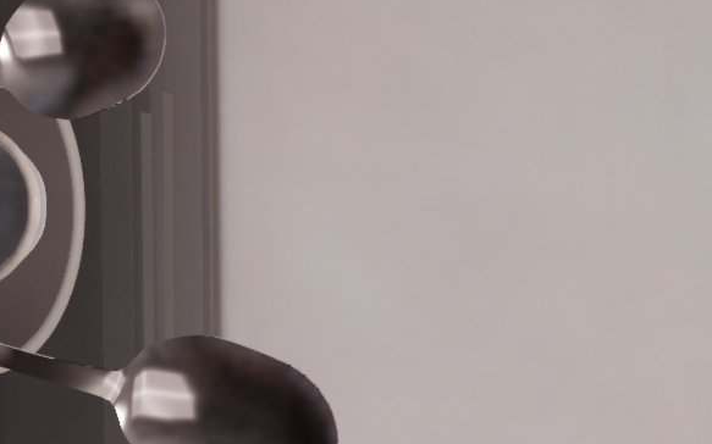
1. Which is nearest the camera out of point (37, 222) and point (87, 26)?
Point (37, 222) sits closer.
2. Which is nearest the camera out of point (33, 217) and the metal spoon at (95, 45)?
Point (33, 217) sits closer.
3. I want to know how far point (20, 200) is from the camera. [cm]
Maybe 19.6 centimetres.
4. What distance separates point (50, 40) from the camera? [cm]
That's 21.1 centimetres.
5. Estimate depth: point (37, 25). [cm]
Around 20.9 centimetres.
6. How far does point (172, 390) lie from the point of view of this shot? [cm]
Somewhere near 20.5 centimetres.
